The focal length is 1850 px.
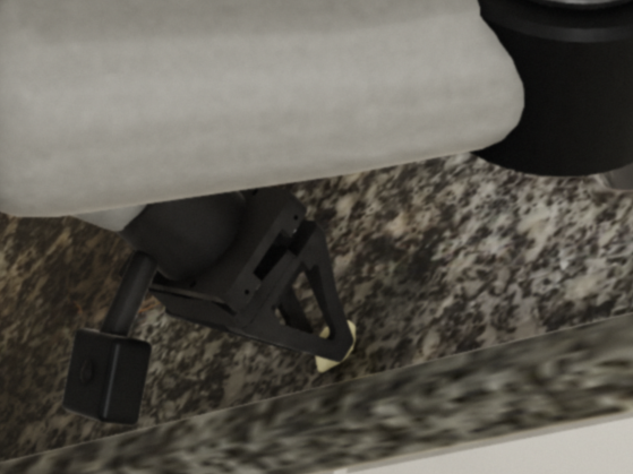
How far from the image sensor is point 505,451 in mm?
945

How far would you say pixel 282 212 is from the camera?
902 mm

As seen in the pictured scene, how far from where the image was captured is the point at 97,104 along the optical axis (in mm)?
565

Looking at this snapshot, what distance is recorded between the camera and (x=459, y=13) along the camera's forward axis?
1.938 ft

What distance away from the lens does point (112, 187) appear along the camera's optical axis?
0.582m

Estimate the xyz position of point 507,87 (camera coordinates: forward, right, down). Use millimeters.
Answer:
(597, 62, -48)

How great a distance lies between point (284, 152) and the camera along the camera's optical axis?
1.926ft

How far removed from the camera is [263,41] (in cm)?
57.6

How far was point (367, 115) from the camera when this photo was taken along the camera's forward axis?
58.6 centimetres

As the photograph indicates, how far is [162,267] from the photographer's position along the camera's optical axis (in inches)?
36.17
